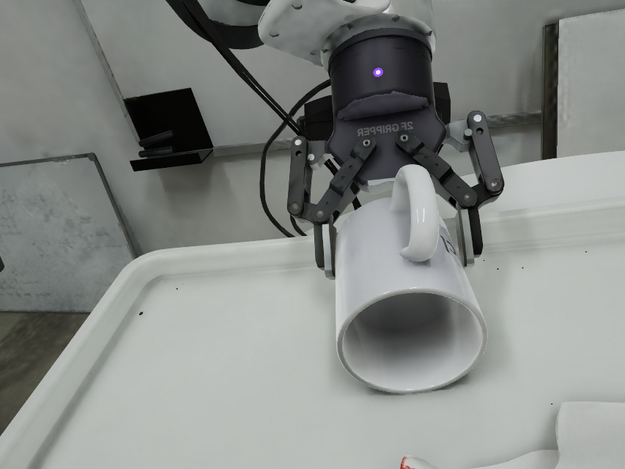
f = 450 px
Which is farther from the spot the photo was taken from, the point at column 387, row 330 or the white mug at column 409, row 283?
point at column 387, row 330
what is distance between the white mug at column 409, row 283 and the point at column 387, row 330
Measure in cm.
8.9
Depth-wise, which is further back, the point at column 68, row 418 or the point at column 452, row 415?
point at column 68, row 418
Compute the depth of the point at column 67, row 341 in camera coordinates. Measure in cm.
156.1
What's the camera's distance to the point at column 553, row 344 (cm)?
27.7
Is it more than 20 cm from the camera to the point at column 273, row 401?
yes
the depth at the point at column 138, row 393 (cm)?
31.8
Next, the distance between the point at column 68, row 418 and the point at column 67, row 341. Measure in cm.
143.9
